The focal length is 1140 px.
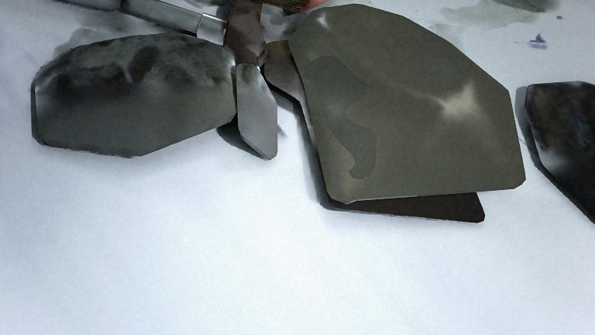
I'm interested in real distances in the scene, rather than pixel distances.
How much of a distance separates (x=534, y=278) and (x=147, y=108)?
0.296 m

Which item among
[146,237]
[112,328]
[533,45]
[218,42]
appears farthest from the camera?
[533,45]

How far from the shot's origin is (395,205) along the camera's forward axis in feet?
2.635

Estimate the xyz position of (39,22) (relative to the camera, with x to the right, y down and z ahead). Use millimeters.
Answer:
(-197, -111, 868)

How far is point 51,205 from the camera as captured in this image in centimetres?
75.7

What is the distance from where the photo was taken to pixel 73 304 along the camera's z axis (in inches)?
27.94

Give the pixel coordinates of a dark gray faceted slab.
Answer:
(139, 103)

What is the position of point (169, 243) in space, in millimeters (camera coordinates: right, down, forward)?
(-85, 50, 754)

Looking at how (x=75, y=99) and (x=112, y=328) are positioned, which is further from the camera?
(x=75, y=99)

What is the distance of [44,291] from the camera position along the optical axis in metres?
0.712

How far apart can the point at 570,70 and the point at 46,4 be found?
42.9 centimetres

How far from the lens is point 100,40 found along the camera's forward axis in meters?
0.867

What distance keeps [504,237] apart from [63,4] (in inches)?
14.99

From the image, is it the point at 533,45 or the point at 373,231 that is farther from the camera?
the point at 533,45

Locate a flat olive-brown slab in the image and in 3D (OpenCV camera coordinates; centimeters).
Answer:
(409, 116), at (8.2, -3.7, 83.7)

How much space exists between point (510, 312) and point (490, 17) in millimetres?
305

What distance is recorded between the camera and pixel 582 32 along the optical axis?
0.984 metres

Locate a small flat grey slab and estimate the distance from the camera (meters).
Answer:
[250, 117], 0.817 meters

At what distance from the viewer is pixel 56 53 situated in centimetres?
85.0

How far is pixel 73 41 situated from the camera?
2.825 feet
